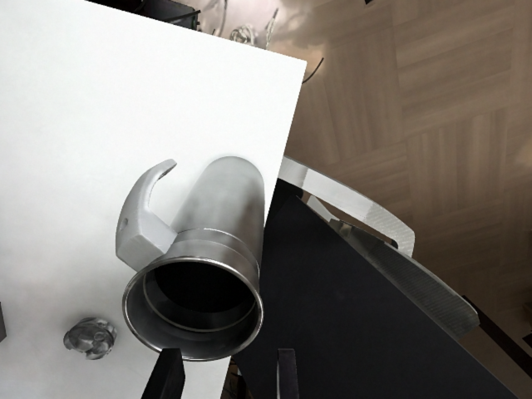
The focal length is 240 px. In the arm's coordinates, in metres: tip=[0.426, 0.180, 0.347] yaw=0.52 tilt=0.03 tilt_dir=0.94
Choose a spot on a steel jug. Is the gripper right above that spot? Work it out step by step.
Steel jug: at (204, 311)
Where the gripper would land: (250, 179)
Gap right in the picture: about -0.032 m
Gap up in the picture: about -0.050 m
Picture right, in the arm's axes = (cos(yaw), sin(yaw)) = (cos(0.52), sin(0.52)) = (0.868, 0.497)
Picture up, in the arm's axes = (-sin(yaw), cos(yaw)) = (-0.497, 0.868)
Move = gap right * picture right + gap up * picture up = -0.032 * (0.868, 0.497) + (-0.050) * (-0.497, 0.868) = (-0.003, -0.059) m
Goal = tip + move = (0.426, 0.180) + (-0.003, -0.059) = (0.423, 0.121) m
Distance to move = sqrt((-0.003)^2 + (-0.059)^2) = 0.059 m
Lined up (within 0.02 m)? 0.059 >= 0.02, so no
